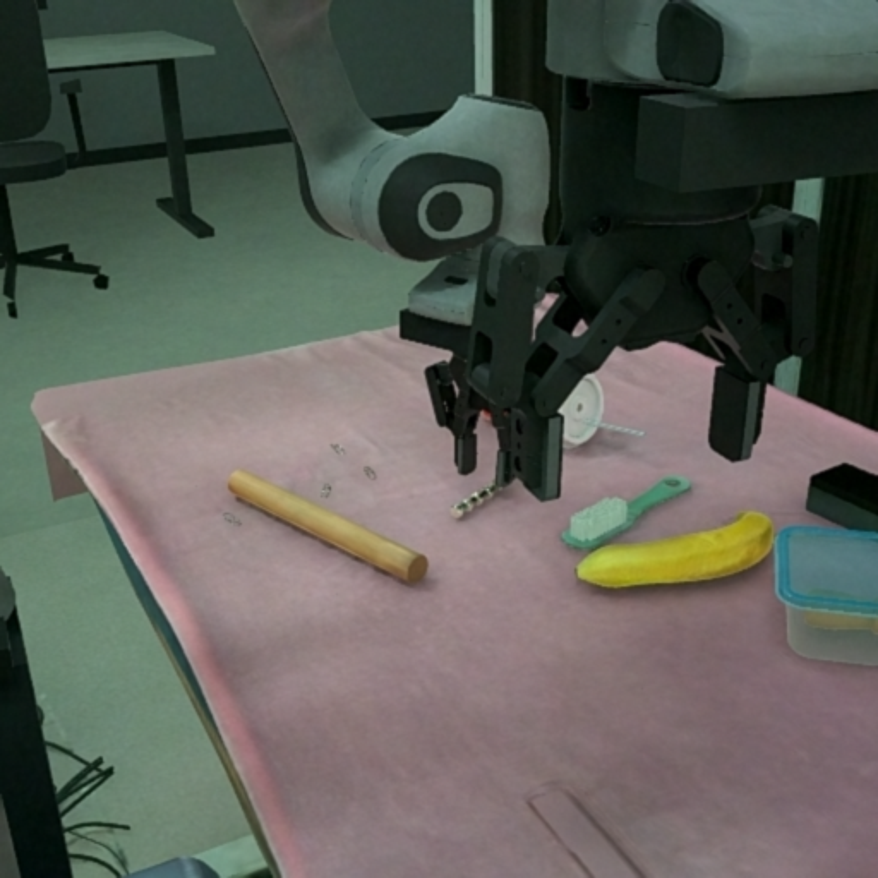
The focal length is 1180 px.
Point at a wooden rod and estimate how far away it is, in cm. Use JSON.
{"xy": [384, 556], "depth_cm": 98.9}
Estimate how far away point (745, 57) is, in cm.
33.9
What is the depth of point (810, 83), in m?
0.348
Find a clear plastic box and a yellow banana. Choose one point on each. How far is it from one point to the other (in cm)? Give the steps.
Clear plastic box: at (846, 637), depth ≈ 85.1 cm
Yellow banana: at (719, 561), depth ≈ 96.1 cm
Difference across the image ≈ 7.8 cm
Depth difference = 96.1 - 85.1 = 11.0 cm
Distance = √(difference across the image² + depth difference²) = √(7.8² + 11.0²) = 13.5 cm
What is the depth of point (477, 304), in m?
0.442
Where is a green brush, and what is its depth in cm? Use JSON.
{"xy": [589, 523], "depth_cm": 102.7}
